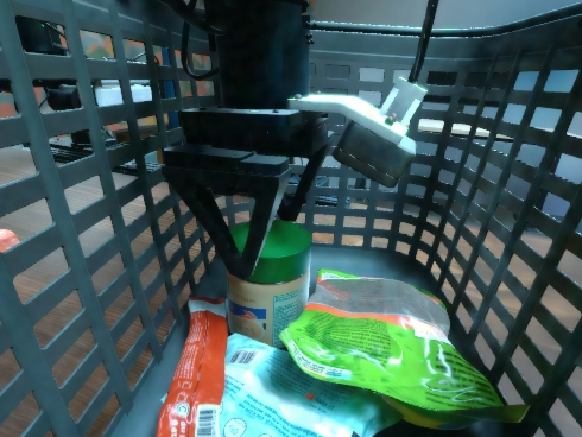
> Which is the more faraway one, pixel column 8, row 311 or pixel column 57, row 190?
Pixel column 57, row 190 lies farther out.
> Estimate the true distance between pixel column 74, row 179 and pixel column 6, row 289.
Looks like 5.5 cm.
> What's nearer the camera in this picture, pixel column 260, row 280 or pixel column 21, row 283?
Pixel column 260, row 280 is nearer.
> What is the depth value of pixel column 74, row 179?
Looks like 15.7 cm.
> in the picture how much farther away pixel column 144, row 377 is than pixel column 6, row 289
8.8 cm farther.
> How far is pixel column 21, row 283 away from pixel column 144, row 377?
Looks like 26.0 cm.
